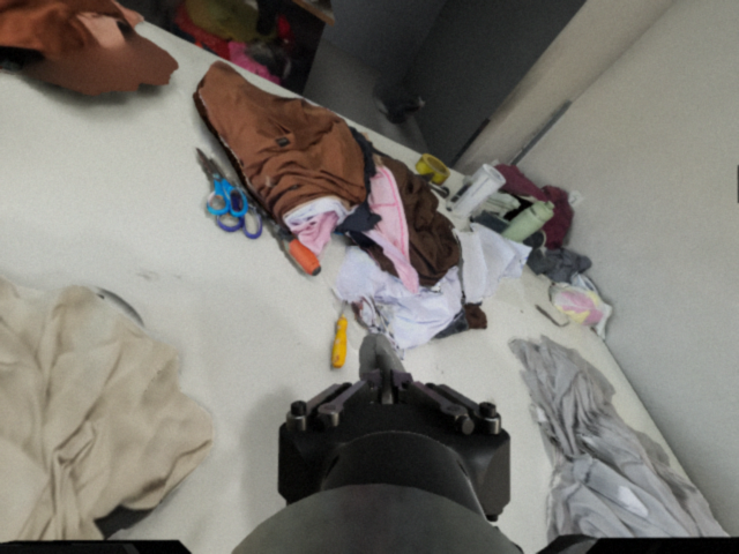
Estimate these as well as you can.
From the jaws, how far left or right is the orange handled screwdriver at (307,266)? Left 12.7 cm.
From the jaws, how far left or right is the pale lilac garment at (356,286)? Left 4.7 cm.
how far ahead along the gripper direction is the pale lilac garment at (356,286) 29.2 cm.
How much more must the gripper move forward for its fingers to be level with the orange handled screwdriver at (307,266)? 24.5 cm.
